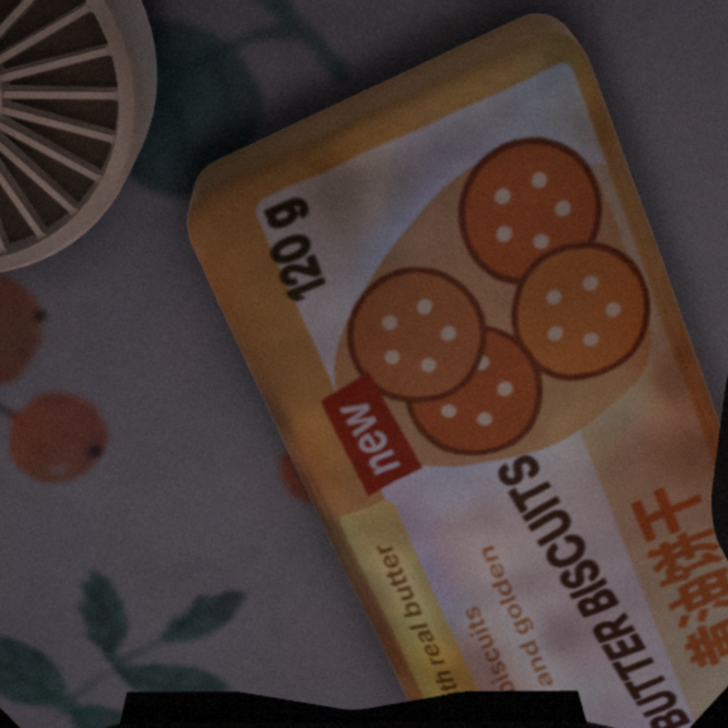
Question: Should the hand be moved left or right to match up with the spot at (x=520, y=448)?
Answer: For the spot at (x=520, y=448), it's right.

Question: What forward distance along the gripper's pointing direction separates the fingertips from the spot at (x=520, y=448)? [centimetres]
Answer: 7.8 centimetres or so.

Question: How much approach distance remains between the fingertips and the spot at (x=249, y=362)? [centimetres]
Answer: Approx. 8.4 centimetres.

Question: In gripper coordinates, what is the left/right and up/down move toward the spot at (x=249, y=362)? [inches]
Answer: The sideways and vertical offset from the gripper's axis to the spot at (x=249, y=362) is 0.6 inches to the left and 1.1 inches down.

